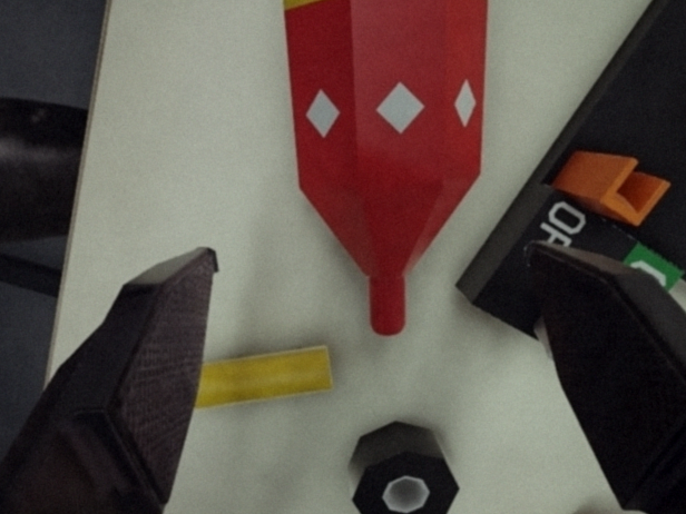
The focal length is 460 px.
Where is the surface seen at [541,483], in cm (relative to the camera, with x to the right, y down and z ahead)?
(9.8, 11.3, 22.6)

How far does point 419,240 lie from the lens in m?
0.139

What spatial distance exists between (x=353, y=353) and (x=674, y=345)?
0.464ft

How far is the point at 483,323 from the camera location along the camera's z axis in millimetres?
197

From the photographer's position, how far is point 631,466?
6.9cm

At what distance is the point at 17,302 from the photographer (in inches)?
37.70

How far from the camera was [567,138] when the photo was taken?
0.169 metres

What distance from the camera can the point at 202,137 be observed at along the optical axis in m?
0.165

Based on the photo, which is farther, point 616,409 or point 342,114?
point 342,114

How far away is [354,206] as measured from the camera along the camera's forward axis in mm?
127

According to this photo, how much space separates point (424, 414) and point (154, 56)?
0.181 metres

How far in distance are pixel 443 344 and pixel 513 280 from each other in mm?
45

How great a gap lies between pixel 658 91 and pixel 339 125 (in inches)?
4.76

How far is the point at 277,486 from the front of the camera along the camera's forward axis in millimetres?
213

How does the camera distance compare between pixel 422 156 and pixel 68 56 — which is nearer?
pixel 422 156

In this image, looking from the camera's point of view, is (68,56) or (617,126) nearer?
(617,126)

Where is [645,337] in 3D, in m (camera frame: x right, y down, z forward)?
(0.043, 0.012, 0.067)

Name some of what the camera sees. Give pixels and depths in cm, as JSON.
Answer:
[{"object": "weight", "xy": [397, 497], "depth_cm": 20.1}, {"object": "red octagonal vessel", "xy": [369, 162], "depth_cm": 11.9}]
